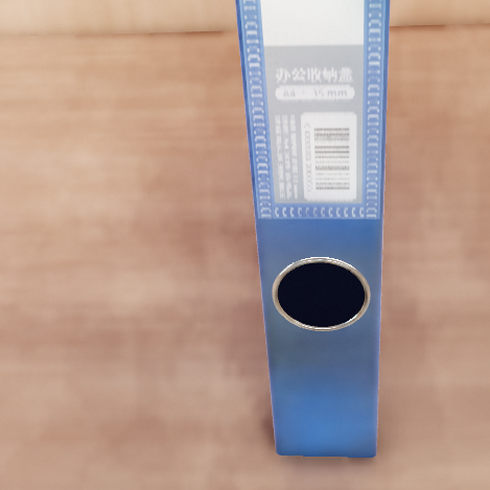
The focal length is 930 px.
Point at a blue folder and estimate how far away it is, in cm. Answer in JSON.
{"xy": [326, 251], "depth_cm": 26.7}
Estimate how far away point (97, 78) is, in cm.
54.5
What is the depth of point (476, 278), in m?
0.401
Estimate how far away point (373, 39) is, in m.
0.221
